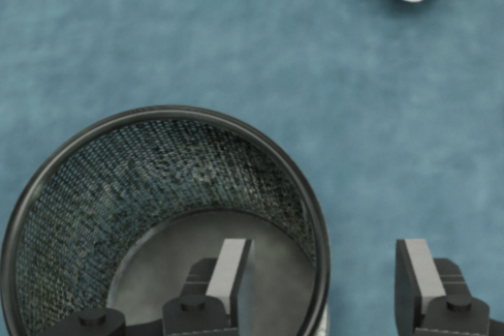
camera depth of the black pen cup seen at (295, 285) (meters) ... 0.32
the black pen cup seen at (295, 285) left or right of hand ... left
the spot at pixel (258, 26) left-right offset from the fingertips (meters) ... 0.03 left
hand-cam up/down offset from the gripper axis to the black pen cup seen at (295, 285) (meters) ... 0.04 down
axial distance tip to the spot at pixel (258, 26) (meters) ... 0.17
